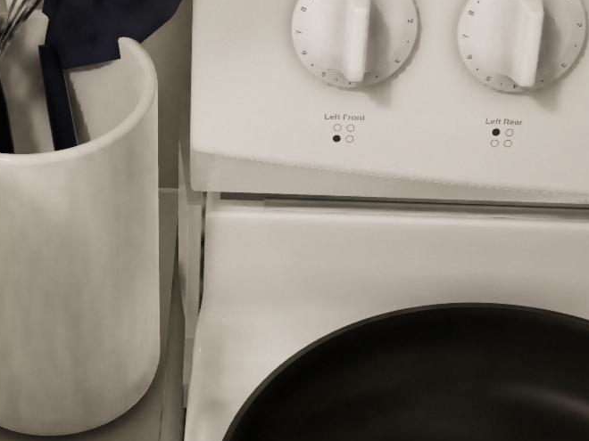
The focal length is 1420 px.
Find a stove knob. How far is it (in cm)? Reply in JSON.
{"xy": [535, 15], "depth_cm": 59.1}
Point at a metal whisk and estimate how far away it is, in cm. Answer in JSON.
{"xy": [22, 20], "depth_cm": 64.5}
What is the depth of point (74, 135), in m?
0.702
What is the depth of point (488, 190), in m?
0.674
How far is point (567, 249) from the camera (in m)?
0.720
